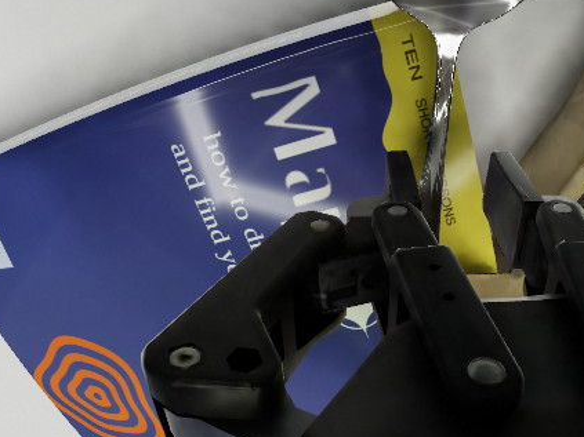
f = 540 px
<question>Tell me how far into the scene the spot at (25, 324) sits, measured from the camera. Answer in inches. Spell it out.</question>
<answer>Ten inches</answer>
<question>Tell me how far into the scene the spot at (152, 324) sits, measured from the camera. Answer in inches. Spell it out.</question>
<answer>Nine inches</answer>
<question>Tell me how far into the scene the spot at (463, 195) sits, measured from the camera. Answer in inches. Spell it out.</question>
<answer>Eight inches</answer>
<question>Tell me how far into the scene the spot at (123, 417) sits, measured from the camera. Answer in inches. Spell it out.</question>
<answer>Eleven inches</answer>
